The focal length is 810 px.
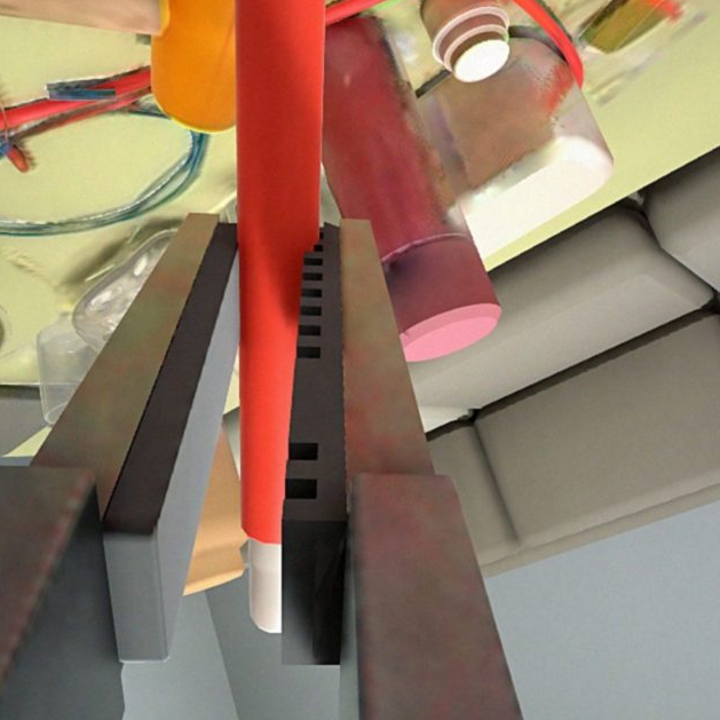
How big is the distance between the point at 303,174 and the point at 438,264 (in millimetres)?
372

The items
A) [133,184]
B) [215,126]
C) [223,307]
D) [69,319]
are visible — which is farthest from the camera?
[69,319]

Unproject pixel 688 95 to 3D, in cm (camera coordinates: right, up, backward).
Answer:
(30.5, 24.6, -74.6)

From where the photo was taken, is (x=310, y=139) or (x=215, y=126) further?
(x=215, y=126)

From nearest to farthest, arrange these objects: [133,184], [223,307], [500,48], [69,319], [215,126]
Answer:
1. [223,307]
2. [215,126]
3. [500,48]
4. [133,184]
5. [69,319]

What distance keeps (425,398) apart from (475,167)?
1.33 meters

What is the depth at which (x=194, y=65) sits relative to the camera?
0.41m

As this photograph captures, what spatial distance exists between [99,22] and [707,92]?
0.58 meters

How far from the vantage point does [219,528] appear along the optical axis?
778 millimetres

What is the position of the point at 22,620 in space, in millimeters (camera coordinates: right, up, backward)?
(-14, -11, -35)

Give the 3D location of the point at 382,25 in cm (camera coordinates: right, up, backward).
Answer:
(1.5, 21.2, -51.2)

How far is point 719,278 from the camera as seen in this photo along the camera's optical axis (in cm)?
169.3

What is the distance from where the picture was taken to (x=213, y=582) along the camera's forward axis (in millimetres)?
795

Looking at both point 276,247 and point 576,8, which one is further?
point 576,8

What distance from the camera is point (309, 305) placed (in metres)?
0.07

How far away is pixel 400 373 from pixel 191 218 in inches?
1.63

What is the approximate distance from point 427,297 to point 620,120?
1.355ft

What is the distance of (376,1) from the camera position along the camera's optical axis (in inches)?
19.06

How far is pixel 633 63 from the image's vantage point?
2.171 ft

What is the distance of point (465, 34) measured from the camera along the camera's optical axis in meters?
0.49

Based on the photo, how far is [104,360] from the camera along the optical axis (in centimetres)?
6.2

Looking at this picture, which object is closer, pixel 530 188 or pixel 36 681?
pixel 36 681

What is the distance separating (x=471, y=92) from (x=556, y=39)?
0.07 metres
